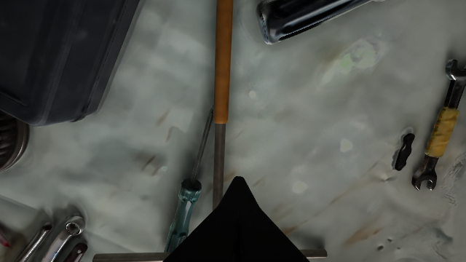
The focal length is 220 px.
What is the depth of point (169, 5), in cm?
15.2
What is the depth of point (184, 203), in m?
0.17
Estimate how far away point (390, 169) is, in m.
0.17
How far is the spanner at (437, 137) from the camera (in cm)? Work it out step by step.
Physical size ~ 8.3 cm
Edges: (425, 179), (458, 69)
Size in pixels = sqrt((458 - 425)**2 + (179 - 69)**2) = 115 px
Distance = focal length * physical size / size in pixels = 220 * 8.3 / 115 = 15.9 cm
